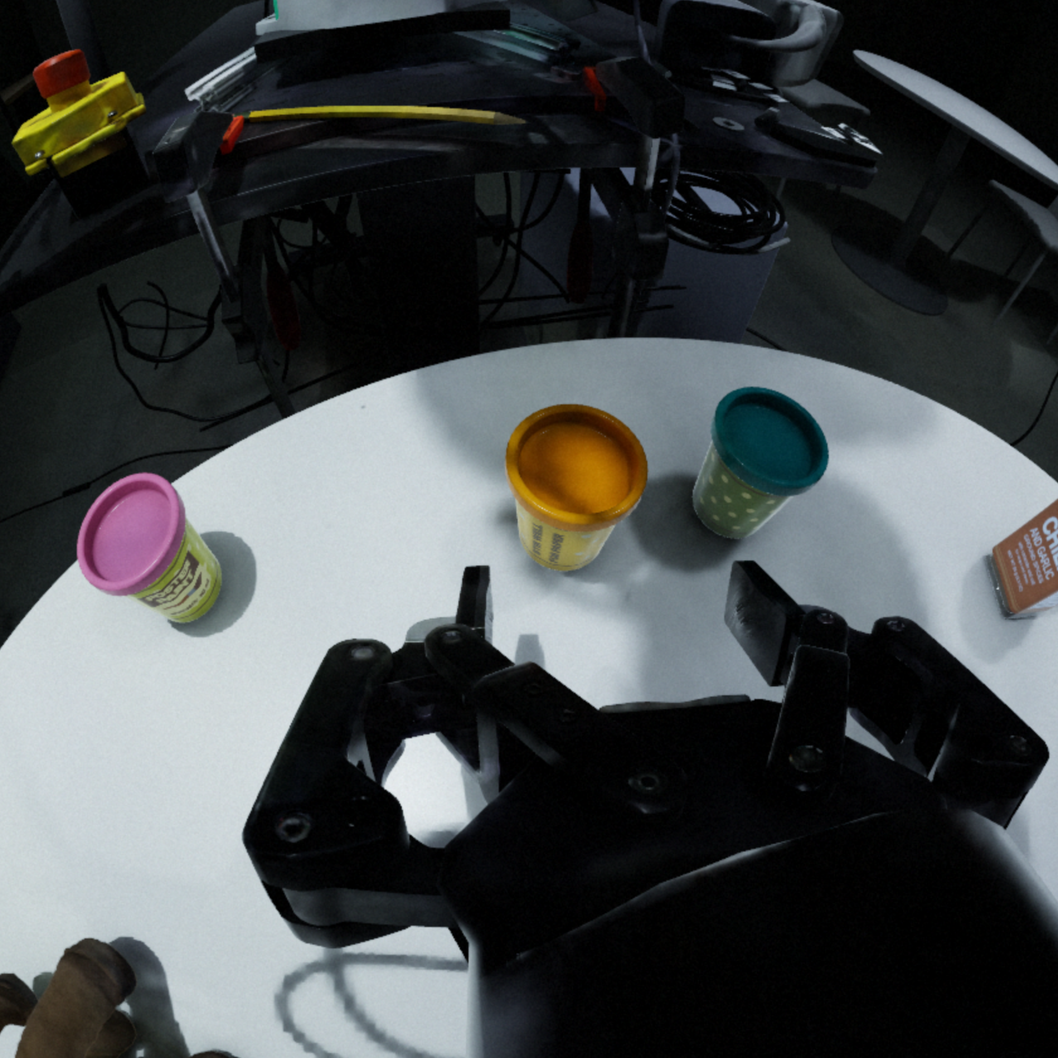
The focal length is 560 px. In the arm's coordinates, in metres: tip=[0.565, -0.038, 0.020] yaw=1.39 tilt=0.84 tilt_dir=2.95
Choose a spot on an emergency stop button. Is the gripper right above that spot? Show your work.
Emergency stop button: pixel (102, 131)
Where the gripper would land: (583, 634)
Offset right in the image ≈ -0.249 m
Offset up in the image ≈ 0.222 m
Image right, in the arm's axes = (cos(yaw), sin(yaw)) = (cos(1.39), sin(1.39)) = (0.180, 0.984)
Image up, in the arm's axes = (-sin(yaw), cos(yaw)) = (-0.984, 0.180)
Move = offset right · image right + offset up · image up = -0.249 · (0.180, 0.984) + 0.222 · (-0.984, 0.180) = (-0.263, -0.205) m
Target = tip + move = (0.565, -0.038) + (-0.263, -0.205) = (0.302, -0.243) m
Length of the move = √((-0.263)² + (-0.205)²) = 0.333 m
Lined up (within 0.02 m)? 0.333 ≥ 0.02, so no
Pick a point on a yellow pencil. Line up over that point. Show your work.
Yellow pencil: pixel (446, 112)
Where the gripper would land: (583, 634)
Offset right in the image ≈ -0.059 m
Offset up in the image ≈ 0.222 m
Image right, in the arm's axes = (cos(yaw), sin(yaw)) = (cos(1.39), sin(1.39)) = (0.180, 0.984)
Image up, in the arm's axes = (-sin(yaw), cos(yaw)) = (-0.984, 0.180)
Move = offset right · image right + offset up · image up = -0.059 · (0.180, 0.984) + 0.222 · (-0.984, 0.180) = (-0.229, -0.018) m
Target = tip + move = (0.565, -0.038) + (-0.229, -0.018) = (0.336, -0.056) m
Length of the move = √((-0.229)² + (-0.018)²) = 0.230 m
Lined up before the move (within 0.02 m)? 0.230 ≥ 0.02, so no
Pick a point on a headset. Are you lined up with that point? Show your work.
Headset: pixel (693, 39)
Where the gripper would land: (583, 634)
Offset right in the image ≈ 0.111 m
Offset up in the image ≈ 0.392 m
Image right, in the arm's axes = (cos(yaw), sin(yaw)) = (cos(1.39), sin(1.39)) = (0.180, 0.984)
Image up, in the arm's axes = (-sin(yaw), cos(yaw)) = (-0.984, 0.180)
Move = offset right · image right + offset up · image up = 0.111 · (0.180, 0.984) + 0.392 · (-0.984, 0.180) = (-0.366, 0.180) m
Target = tip + move = (0.565, -0.038) + (-0.366, 0.180) = (0.199, 0.142) m
Length of the move = √((-0.366)² + 0.180²) = 0.408 m
Lined up (within 0.02 m)? 0.408 ≥ 0.02, so no
